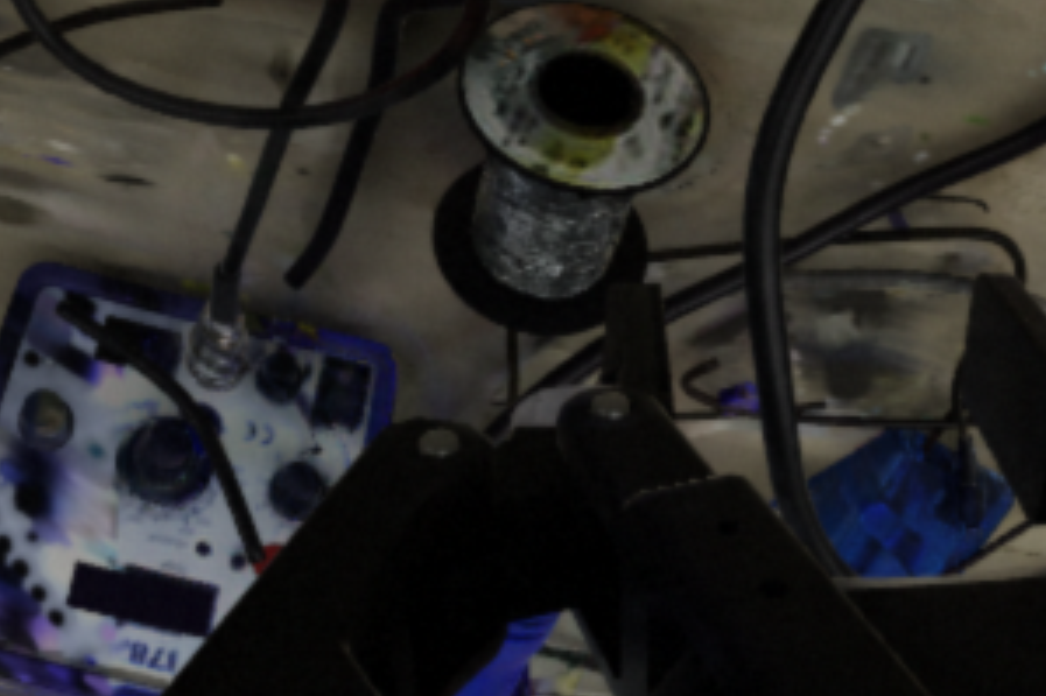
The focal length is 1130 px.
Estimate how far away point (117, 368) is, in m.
0.313
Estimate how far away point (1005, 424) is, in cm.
15.0
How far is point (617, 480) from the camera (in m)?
0.108
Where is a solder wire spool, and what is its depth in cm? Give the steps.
Position in the image: (557, 232)
Edge pixels: (486, 317), (622, 13)
Size in the image = √((622 − 486)² + (317 − 13)²) = 333 px
Actual size ≈ 7.4 cm
Depth = focal length × actual size / size in the image = 1130 × 7.4 / 333 = 25.1 cm
